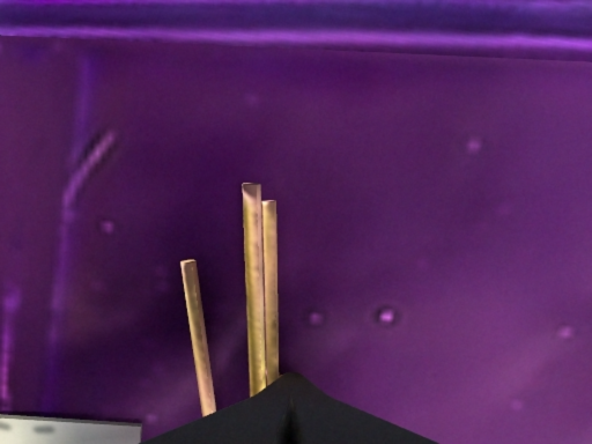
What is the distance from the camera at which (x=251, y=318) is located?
0.410 feet

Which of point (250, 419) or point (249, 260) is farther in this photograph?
point (249, 260)

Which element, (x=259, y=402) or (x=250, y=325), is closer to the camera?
(x=259, y=402)

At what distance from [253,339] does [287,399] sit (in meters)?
0.035

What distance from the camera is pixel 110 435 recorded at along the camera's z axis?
5.27 inches

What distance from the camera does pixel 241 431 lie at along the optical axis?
6.9 cm

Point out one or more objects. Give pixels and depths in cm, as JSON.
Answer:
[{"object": "thin bamboo stick", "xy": [252, 245], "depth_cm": 12.1}]

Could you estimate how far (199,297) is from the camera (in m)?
0.124

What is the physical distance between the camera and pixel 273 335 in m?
0.126

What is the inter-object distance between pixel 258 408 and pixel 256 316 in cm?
4.1

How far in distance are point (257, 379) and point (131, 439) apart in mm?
38

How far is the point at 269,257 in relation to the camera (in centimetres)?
12.1

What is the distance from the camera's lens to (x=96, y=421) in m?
0.134

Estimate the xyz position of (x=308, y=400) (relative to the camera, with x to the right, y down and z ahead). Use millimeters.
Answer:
(2, 31, 91)

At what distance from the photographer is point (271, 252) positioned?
121 millimetres

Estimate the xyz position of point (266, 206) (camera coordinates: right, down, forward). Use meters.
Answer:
(-0.007, -0.004, 0.119)

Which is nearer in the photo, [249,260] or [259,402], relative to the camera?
[259,402]
